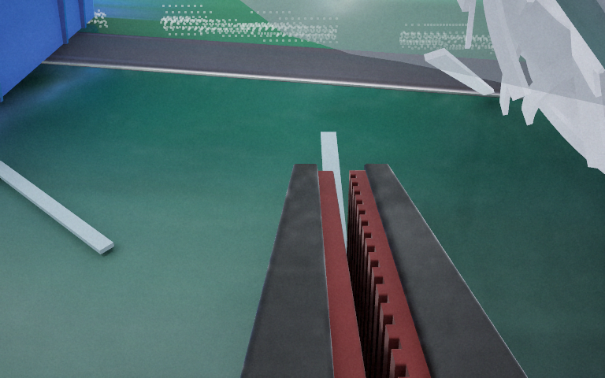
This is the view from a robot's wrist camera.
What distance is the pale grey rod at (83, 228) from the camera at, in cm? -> Roughly 15.4 cm from the viewpoint.
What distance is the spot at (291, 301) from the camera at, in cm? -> Roughly 6.1 cm from the viewpoint.
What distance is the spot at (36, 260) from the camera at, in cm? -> Roughly 14.7 cm from the viewpoint.
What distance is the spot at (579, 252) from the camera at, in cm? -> Roughly 15.1 cm from the viewpoint.
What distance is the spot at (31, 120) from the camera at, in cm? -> Roughly 20.8 cm from the viewpoint.
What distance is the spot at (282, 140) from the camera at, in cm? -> Roughly 19.8 cm from the viewpoint.
